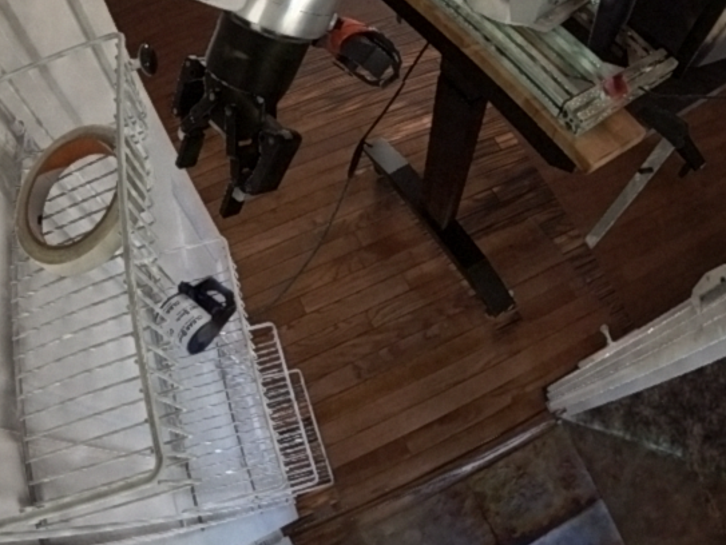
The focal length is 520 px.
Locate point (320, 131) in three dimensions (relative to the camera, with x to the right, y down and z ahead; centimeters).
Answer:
(-14.2, -45.9, 164.7)

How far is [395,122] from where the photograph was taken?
5.433 feet

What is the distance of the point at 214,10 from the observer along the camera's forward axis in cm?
192.3

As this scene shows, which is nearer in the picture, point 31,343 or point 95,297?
point 31,343

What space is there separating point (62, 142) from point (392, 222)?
1238 mm

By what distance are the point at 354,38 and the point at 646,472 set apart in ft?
4.42

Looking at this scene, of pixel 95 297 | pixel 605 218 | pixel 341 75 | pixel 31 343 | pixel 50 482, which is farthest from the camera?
pixel 341 75

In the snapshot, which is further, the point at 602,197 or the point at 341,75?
the point at 341,75

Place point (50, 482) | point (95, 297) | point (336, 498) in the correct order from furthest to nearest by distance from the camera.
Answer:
point (336, 498)
point (95, 297)
point (50, 482)

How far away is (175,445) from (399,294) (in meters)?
0.93

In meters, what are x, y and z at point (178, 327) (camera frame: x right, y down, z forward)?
(-0.203, 0.059, 0.544)

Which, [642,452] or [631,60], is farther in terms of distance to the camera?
[642,452]

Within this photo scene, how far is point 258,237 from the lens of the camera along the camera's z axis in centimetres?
150.5

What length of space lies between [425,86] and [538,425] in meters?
1.17

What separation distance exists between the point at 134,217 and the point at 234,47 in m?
0.15

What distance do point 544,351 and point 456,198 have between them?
1.644 feet

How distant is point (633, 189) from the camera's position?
703 millimetres

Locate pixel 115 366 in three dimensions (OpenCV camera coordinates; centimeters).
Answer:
(-23.7, 8.7, 45.2)

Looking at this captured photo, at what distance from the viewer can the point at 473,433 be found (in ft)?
4.18

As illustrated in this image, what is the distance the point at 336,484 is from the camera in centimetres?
123.4

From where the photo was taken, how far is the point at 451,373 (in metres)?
1.34

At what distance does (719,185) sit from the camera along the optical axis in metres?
1.56

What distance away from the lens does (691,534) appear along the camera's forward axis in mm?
1117
